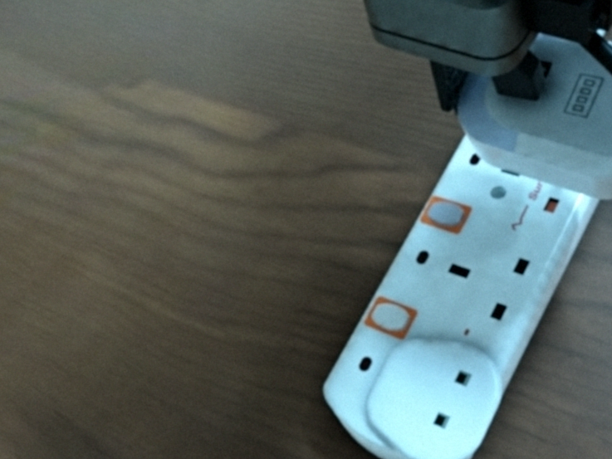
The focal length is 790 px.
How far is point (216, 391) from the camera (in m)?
0.369
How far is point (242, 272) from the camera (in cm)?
39.4
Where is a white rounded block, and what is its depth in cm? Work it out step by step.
Pixel: (450, 421)
Opposite edges: (404, 457), (461, 342)
Apparent size = √((461 - 404)² + (457 - 342)²) = 128 px
True size ≈ 5.2 cm
Distance = focal length × true size / apparent size = 790 × 5.2 / 128 = 32.1 cm
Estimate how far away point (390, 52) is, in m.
0.428
